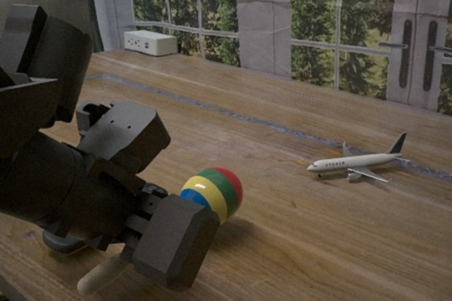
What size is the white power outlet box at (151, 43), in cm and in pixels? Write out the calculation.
Real size ≈ 15.3 cm
Edges: (124, 38), (177, 49)
Size in the image = √((177 - 124)² + (49 - 38)²) = 54 px
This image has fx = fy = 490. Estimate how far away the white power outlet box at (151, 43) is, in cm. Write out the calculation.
Distance = focal length · real size / size in the image = 490 · 15.3 / 54 = 138.8 cm
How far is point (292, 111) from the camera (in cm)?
89.1
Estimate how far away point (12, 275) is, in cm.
43.8
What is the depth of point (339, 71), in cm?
102.1
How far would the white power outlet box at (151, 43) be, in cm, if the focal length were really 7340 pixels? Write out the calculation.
Distance = focal length · real size / size in the image = 7340 · 15.3 / 54 = 2079.7 cm
